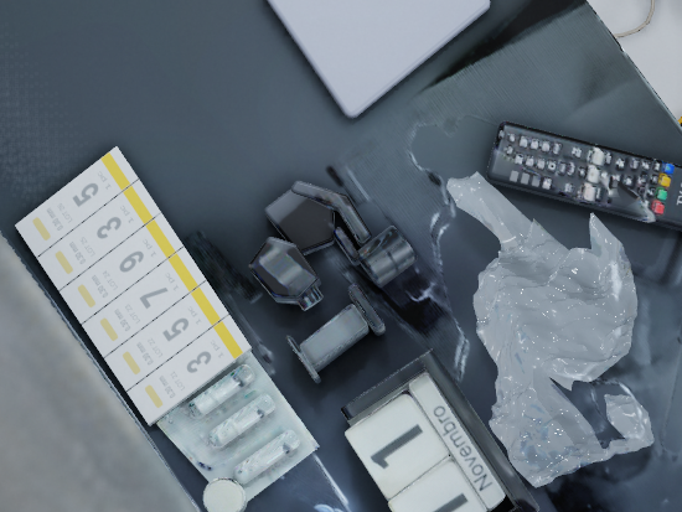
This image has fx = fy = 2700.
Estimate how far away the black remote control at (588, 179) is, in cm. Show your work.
Physical size ≈ 4.6 cm
Edge pixels: (582, 205), (598, 143)
Size in the image = √((598 − 582)² + (205 − 143)²) = 64 px
Depth = focal length × physical size ÷ size in the image = 2700 × 4.6 ÷ 64 = 194.1 cm
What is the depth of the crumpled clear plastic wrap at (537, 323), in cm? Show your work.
Physical size ≈ 11.6 cm
Edge pixels: (477, 334), (637, 305)
Size in the image = √((637 − 477)² + (334 − 305)²) = 163 px
Depth = focal length × physical size ÷ size in the image = 2700 × 11.6 ÷ 163 = 192.1 cm
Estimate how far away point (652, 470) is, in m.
1.955
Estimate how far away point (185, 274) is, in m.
1.979
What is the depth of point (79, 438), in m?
1.320
